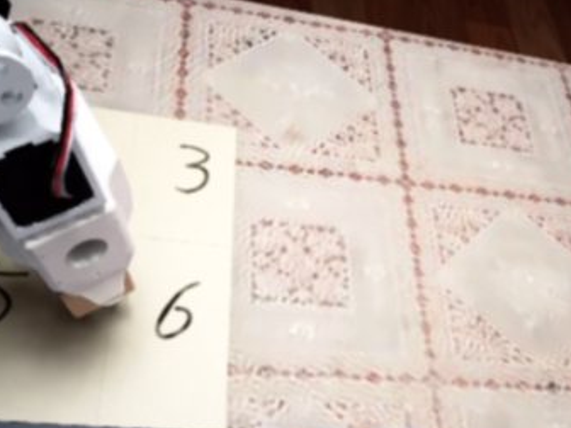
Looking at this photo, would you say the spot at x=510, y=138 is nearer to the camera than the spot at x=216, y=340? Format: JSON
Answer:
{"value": false}
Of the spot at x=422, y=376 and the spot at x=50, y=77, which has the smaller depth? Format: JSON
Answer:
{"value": "spot at x=50, y=77"}
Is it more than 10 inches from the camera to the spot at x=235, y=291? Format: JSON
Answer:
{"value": true}
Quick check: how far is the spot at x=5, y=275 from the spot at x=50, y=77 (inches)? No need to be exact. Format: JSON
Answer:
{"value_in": 7}
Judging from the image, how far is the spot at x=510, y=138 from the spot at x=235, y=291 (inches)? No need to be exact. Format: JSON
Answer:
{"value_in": 9}
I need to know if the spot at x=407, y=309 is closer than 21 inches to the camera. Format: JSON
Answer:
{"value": true}
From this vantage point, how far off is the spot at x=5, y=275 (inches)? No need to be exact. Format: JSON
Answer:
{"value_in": 15}
